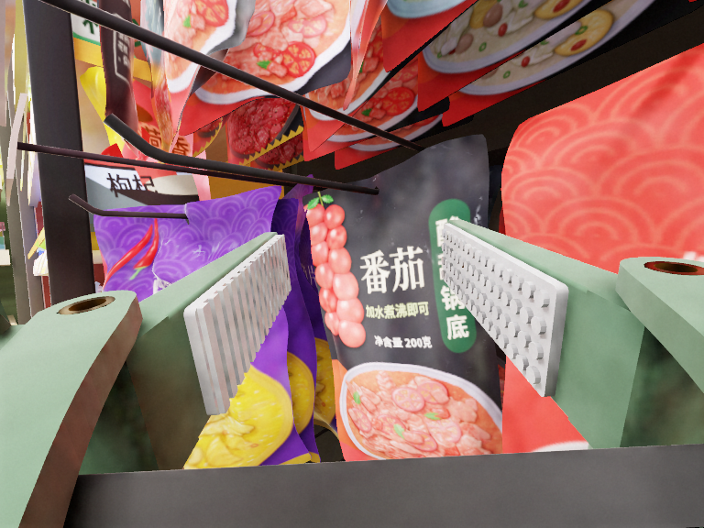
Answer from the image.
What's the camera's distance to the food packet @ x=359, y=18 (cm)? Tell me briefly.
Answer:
Around 15.4 cm.
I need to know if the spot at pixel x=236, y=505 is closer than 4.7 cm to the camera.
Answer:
yes
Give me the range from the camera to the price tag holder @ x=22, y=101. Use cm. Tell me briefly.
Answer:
Depth: 18.2 cm.
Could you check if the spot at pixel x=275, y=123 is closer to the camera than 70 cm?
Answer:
yes
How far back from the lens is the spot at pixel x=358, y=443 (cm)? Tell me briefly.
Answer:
Its depth is about 25.8 cm.
